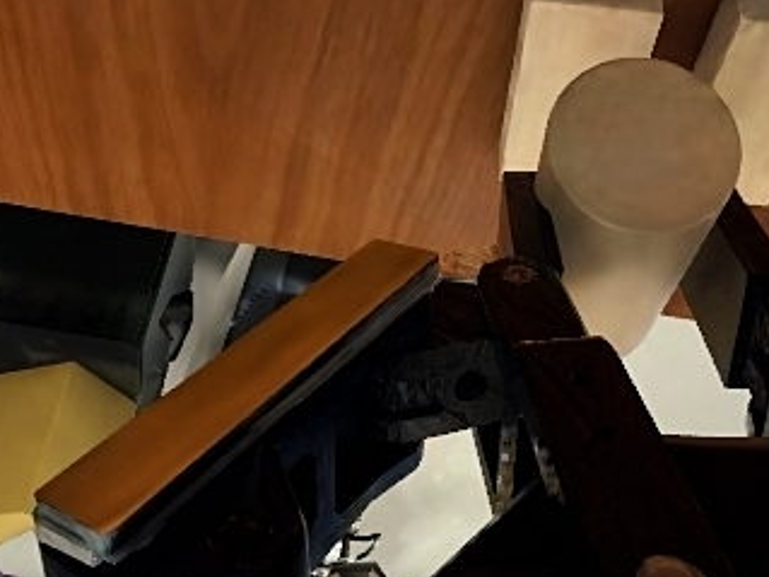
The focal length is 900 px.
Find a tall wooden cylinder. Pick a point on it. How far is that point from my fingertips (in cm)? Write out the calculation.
Where the fingertips would meet: pixel (609, 220), depth ≈ 17.1 cm
Tall wooden cylinder: pixel (632, 211), depth ≈ 13.9 cm
Forward = object depth - fingertip depth = 13.9 - 17.1 = -3.2 cm
Right of the fingertips ≈ -0.2 cm
Down from the fingertips ≈ -0.2 cm
Straight-line distance = √(forward² + right² + down²) = √((-3.2)² + (-0.2)² + (-0.2)²) = 3.2 cm
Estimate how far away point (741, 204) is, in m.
0.15
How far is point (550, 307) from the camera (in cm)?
11.7
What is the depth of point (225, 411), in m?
0.09
